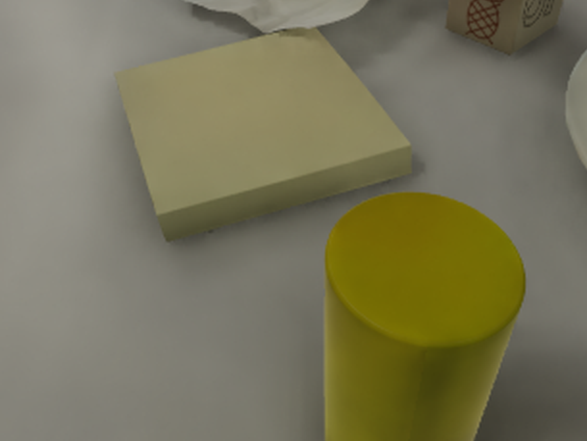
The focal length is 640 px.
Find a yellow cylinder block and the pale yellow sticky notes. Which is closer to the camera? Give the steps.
Yellow cylinder block: pixel (410, 314), depth ≈ 8.8 cm
Pale yellow sticky notes: pixel (222, 160), depth ≈ 19.0 cm
Compare the depths: 8.8 < 19.0
Closer to the camera: yellow cylinder block
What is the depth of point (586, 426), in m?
0.134
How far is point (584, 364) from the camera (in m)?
0.144
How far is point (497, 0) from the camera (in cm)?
22.3
